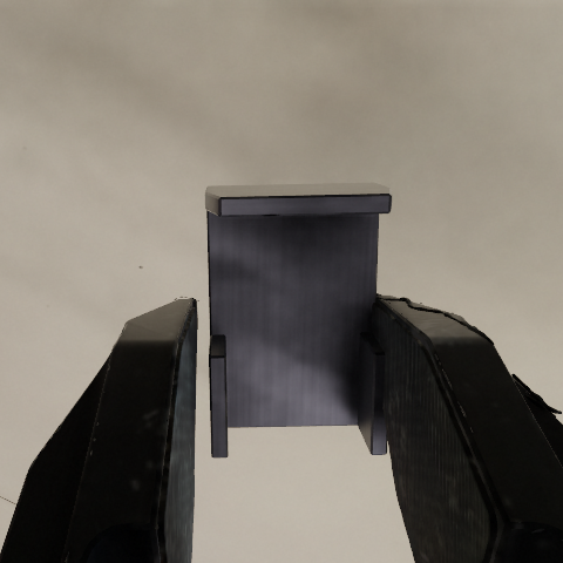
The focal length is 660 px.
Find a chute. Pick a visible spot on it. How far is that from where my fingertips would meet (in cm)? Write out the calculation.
Where the fingertips would meet: pixel (291, 287), depth ≈ 10.4 cm
Chute: pixel (325, 264), depth ≈ 10.1 cm
Forward = object depth - fingertip depth = 10.1 - 10.4 = -0.3 cm
Right of the fingertips ≈ 0.5 cm
Down from the fingertips ≈ -0.4 cm
Straight-line distance = √(forward² + right² + down²) = √((-0.3)² + 0.5² + (-0.4)²) = 0.7 cm
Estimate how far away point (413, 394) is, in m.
0.079
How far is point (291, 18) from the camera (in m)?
0.179
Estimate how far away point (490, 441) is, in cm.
6.1
